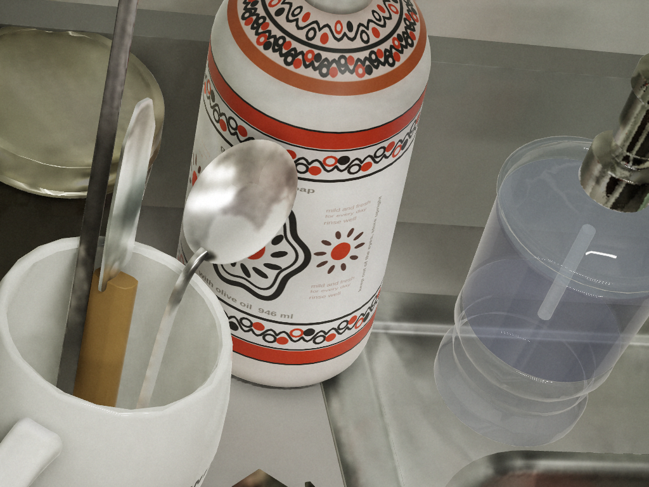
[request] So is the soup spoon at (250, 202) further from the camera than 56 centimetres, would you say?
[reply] Yes
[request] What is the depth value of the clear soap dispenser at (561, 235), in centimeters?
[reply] Roughly 88.6 centimetres
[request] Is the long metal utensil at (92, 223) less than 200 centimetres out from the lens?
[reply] Yes
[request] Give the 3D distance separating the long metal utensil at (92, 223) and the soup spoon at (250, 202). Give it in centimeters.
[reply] Roughly 5.9 centimetres
